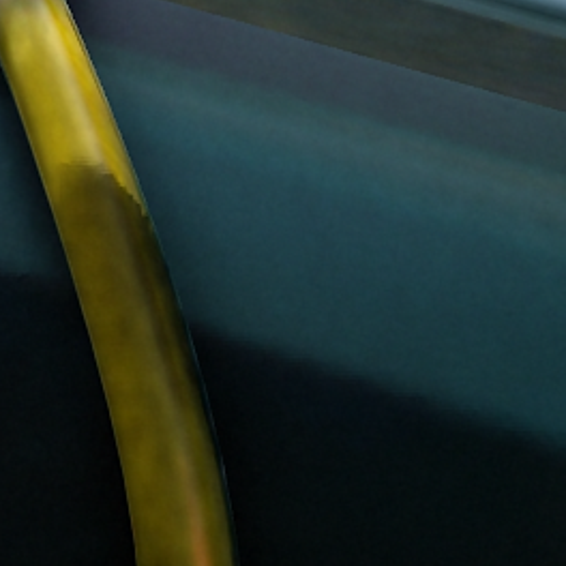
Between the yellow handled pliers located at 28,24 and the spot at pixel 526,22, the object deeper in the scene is the yellow handled pliers located at 28,24.
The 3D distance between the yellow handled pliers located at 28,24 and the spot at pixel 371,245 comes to 0.04 metres.
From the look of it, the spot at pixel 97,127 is 0.14 metres from the camera.
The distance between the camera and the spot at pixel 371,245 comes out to 0.15 metres.
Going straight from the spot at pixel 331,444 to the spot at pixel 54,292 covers 0.03 metres.
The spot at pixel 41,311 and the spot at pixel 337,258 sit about 0.03 metres from each other.
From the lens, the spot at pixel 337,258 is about 0.15 metres away.
